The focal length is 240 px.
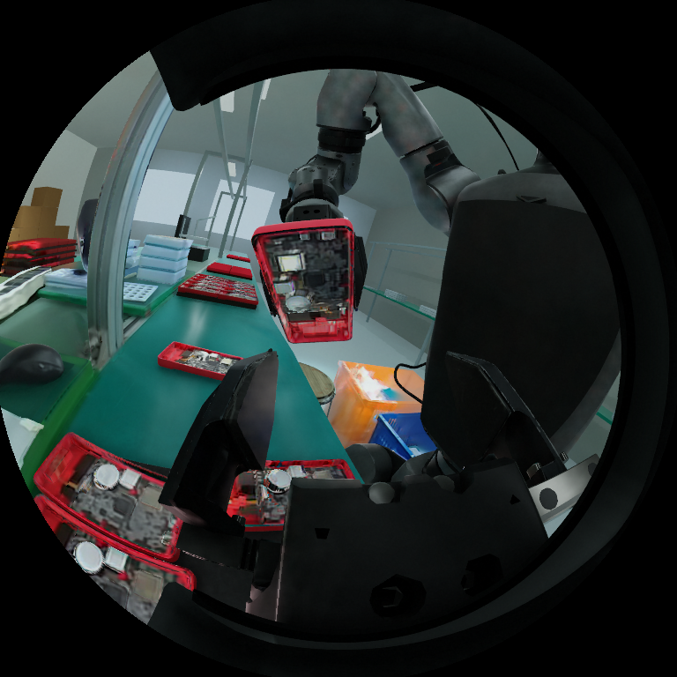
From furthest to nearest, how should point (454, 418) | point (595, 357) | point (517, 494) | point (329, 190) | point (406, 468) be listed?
point (406, 468)
point (329, 190)
point (454, 418)
point (595, 357)
point (517, 494)

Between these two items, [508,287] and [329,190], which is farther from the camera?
[329,190]

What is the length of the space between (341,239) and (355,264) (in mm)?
58

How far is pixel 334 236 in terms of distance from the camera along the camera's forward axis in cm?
13.7

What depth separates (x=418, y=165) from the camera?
0.666 feet

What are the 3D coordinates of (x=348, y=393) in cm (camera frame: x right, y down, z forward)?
(5.5, 29.7, 125.8)

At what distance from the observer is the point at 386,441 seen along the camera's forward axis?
3.154 feet

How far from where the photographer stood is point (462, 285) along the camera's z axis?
172 millimetres

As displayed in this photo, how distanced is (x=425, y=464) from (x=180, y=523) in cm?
28.3

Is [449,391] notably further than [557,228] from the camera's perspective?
Yes

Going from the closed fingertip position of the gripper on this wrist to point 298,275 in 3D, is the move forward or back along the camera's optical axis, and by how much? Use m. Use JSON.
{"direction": "forward", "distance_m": 0.056}

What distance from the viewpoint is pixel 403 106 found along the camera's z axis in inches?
6.20

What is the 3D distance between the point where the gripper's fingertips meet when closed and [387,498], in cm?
8.2

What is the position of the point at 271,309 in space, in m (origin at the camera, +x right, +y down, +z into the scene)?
(-0.055, -0.024, 0.191)

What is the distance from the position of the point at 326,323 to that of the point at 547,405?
199mm

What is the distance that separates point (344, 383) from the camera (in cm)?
132.1

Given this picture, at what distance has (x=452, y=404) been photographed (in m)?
0.195

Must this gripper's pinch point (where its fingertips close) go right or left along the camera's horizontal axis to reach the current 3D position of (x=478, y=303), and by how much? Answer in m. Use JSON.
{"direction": "right", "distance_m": 0.095}

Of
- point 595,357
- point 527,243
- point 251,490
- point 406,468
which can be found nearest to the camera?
point 595,357

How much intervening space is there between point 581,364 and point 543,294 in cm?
5.0

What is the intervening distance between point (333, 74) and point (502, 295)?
0.951 ft

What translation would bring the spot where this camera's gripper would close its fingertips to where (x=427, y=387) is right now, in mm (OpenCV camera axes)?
(83, 44, 127)

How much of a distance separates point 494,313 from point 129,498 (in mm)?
288

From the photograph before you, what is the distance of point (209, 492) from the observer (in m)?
0.045

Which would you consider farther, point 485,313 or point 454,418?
point 454,418

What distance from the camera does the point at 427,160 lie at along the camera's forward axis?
0.635 ft

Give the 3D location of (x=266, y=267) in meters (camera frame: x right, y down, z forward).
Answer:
(-0.050, -0.050, 0.156)
